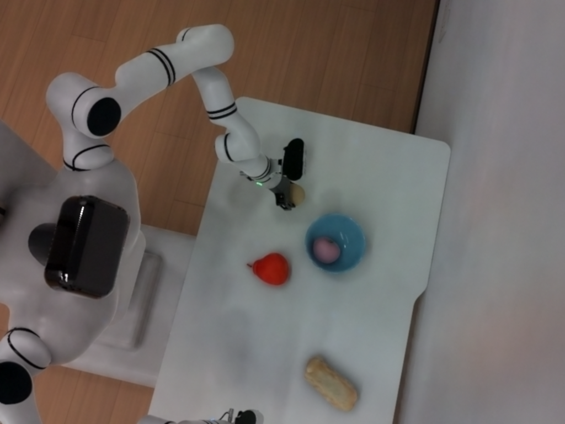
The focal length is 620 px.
please estimate depth for the pink peach at x=329, y=250
Answer:
1.52m
Which of the spot at x=360, y=269 and the spot at x=180, y=164 is the camera farther from?
Answer:
The spot at x=180, y=164
Of the red pear shaped fruit at x=278, y=275 and the spot at x=130, y=317, which sits deeper in the scene?
Answer:
The spot at x=130, y=317
I want to know how far the spot at x=293, y=342 is from the camera.
Answer:
1.52m
camera to the spot at x=506, y=229 distance pls
Answer:
1.06m
What is the true 3D distance from the red pear shaped fruit at x=278, y=275 to the pink peach at x=329, y=250?
Answer:
0.14m
